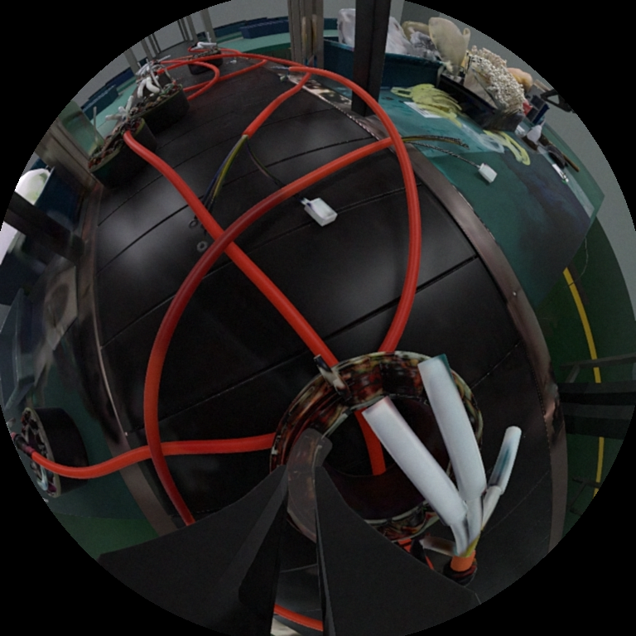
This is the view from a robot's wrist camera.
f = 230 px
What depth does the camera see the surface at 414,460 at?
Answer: About 64 mm
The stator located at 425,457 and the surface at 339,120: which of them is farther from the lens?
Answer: The surface at 339,120
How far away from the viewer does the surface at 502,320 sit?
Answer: About 176 mm
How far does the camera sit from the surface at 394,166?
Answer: About 214 mm
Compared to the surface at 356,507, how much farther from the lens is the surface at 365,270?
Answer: About 88 mm
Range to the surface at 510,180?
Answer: About 222 mm
